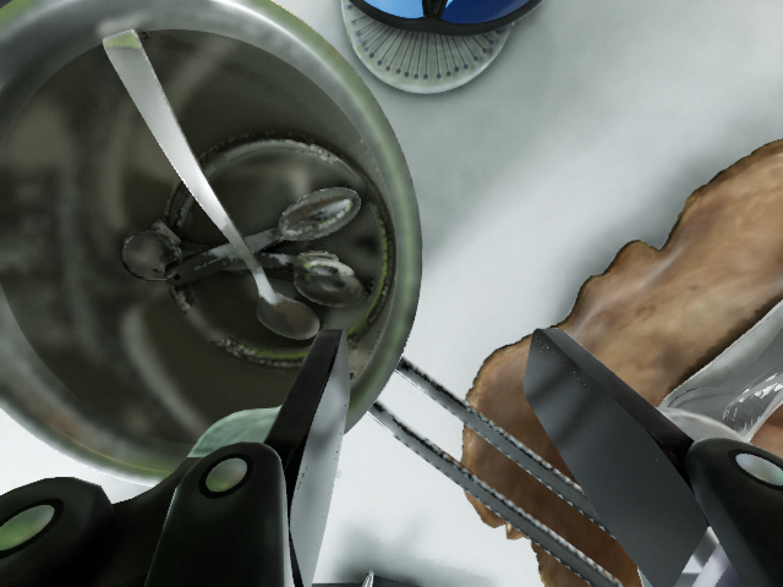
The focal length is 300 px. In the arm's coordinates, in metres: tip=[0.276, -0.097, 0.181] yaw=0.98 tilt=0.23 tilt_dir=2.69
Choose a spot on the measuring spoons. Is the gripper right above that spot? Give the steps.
Measuring spoons: at (321, 218)
Spot straight below the gripper: (415, 292)
Offset right in the picture ≈ -0.062 m
Offset up in the picture ≈ 0.049 m
Picture right, in the arm's axes = (cos(yaw), sin(yaw)) = (cos(0.98), sin(0.98)) = (0.557, 0.830)
Picture up, in the arm's axes = (-sin(yaw), cos(yaw)) = (-0.830, 0.557)
Move = offset right · picture right + offset up · picture up = -0.062 · (0.557, 0.830) + 0.049 · (-0.830, 0.557) = (-0.075, -0.024) m
Target = tip + move = (0.276, -0.097) + (-0.075, -0.024) = (0.201, -0.121) m
Distance to move = √((-0.075)² + (-0.024)²) = 0.079 m
Lined up (within 0.02 m)? 0.079 ≥ 0.02, so no
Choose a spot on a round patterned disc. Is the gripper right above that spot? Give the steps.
Round patterned disc: at (421, 66)
Spot straight below the gripper: (415, 292)
Offset right in the picture ≈ 0.002 m
Offset up in the picture ≈ 0.136 m
Picture right, in the arm's axes = (cos(yaw), sin(yaw)) = (cos(0.98), sin(0.98)) = (0.557, 0.830)
Picture up, in the arm's axes = (-sin(yaw), cos(yaw)) = (-0.830, 0.557)
Move = offset right · picture right + offset up · picture up = 0.002 · (0.557, 0.830) + 0.136 · (-0.830, 0.557) = (-0.112, 0.077) m
Target = tip + move = (0.276, -0.097) + (-0.112, 0.077) = (0.164, -0.020) m
Distance to move = √((-0.112)² + 0.077²) = 0.136 m
Lined up (within 0.02 m)? 0.136 ≥ 0.02, so no
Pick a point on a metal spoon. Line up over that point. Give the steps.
Metal spoon: at (126, 48)
Spot straight below the gripper: (415, 292)
Offset right in the picture ≈ -0.104 m
Offset up in the picture ≈ 0.096 m
Picture right, in the arm's axes = (cos(yaw), sin(yaw)) = (cos(0.98), sin(0.98)) = (0.557, 0.830)
Picture up, in the arm's axes = (-sin(yaw), cos(yaw)) = (-0.830, 0.557)
Move = offset right · picture right + offset up · picture up = -0.104 · (0.557, 0.830) + 0.096 · (-0.830, 0.557) = (-0.138, -0.033) m
Target = tip + move = (0.276, -0.097) + (-0.138, -0.033) = (0.138, -0.130) m
Distance to move = √((-0.138)² + (-0.033)²) = 0.142 m
Lined up already (within 0.02 m)? 0.142 ≥ 0.02, so no
